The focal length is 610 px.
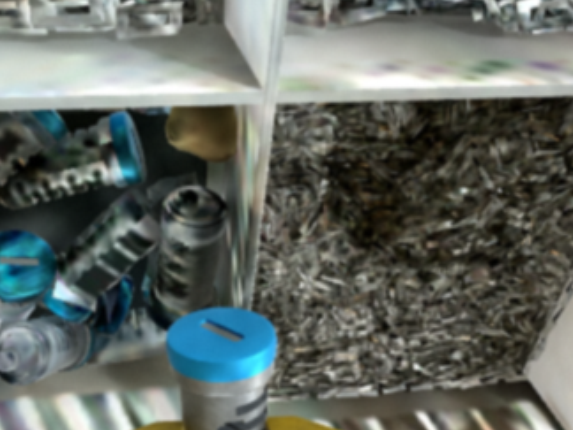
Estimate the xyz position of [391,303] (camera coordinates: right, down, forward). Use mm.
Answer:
(23, 20, 145)

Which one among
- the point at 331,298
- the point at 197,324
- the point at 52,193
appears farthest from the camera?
the point at 331,298

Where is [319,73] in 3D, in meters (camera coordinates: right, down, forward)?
(0.005, -0.021, 0.094)

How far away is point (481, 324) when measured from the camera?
5.99 inches

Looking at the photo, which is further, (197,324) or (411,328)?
(411,328)

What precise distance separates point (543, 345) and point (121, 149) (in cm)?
11.5

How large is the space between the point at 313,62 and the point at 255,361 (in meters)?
0.048

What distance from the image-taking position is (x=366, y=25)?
0.118 m

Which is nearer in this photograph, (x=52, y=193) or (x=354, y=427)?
(x=52, y=193)

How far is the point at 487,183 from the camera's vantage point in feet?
0.419

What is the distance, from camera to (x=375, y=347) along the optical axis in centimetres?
14.9

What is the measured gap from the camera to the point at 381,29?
116 millimetres

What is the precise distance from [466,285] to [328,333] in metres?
0.032

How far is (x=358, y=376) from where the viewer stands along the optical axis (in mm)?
152

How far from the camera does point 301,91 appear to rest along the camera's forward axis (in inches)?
3.46

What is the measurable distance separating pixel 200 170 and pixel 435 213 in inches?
2.03

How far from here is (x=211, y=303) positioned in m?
0.126

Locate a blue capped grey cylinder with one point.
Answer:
(204,360)
